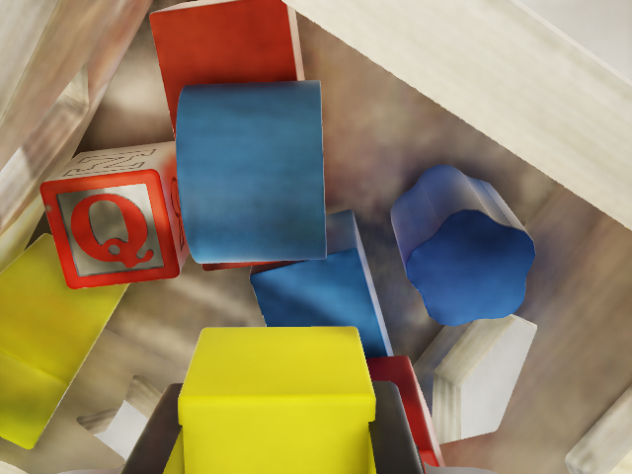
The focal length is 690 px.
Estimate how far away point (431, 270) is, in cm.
16.6
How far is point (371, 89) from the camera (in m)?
0.19
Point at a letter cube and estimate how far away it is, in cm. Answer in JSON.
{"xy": [139, 233], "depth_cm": 17.1}
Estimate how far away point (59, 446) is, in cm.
16.6
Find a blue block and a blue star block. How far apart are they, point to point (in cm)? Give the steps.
Blue block: at (229, 159), depth ≈ 14.3 cm
Blue star block: at (440, 218), depth ≈ 16.4 cm
Offset in the image plane ≈ 4.9 cm
Depth offset = 16.4 − 14.3 = 2.1 cm
Distance = √(offset in the image plane² + depth offset²) = √(4.9² + 2.1²) = 5.3 cm
